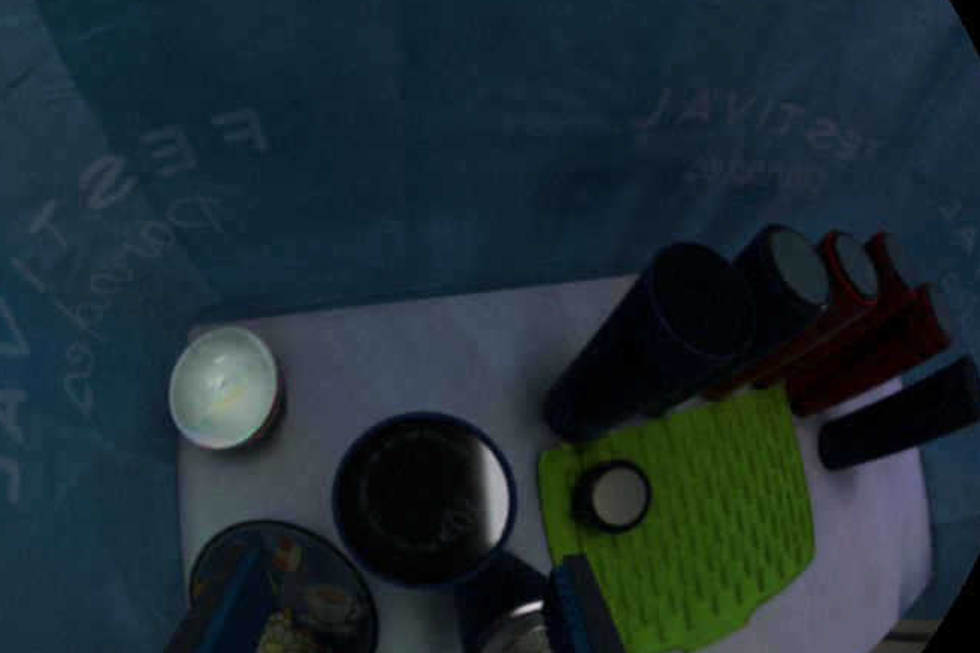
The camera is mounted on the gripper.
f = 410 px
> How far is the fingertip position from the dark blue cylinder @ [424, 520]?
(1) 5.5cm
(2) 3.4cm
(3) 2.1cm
(2) 3.4cm
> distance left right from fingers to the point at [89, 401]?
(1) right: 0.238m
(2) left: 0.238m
(2) left: 0.238m
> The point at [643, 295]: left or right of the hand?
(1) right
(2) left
(1) right
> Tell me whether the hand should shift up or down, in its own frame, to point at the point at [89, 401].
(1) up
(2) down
(2) down
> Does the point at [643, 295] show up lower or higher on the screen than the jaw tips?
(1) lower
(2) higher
(2) higher
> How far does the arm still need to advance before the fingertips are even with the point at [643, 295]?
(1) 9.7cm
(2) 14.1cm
(1) 9.7cm
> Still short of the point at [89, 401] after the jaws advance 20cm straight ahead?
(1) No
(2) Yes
(1) No
